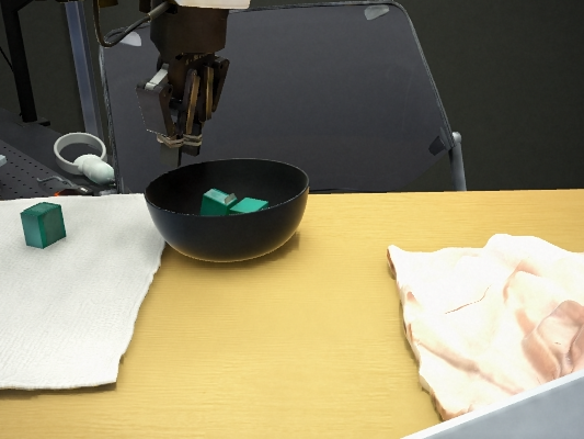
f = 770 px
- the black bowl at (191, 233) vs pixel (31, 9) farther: Pixel (31, 9).
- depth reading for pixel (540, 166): 2541 mm.
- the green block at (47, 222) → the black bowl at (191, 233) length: 187 mm.
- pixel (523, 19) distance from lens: 2364 mm.
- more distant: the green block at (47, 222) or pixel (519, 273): The green block at (47, 222).
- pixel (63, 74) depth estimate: 2547 mm.
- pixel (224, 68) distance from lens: 821 mm.
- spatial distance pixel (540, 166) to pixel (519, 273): 2021 mm.
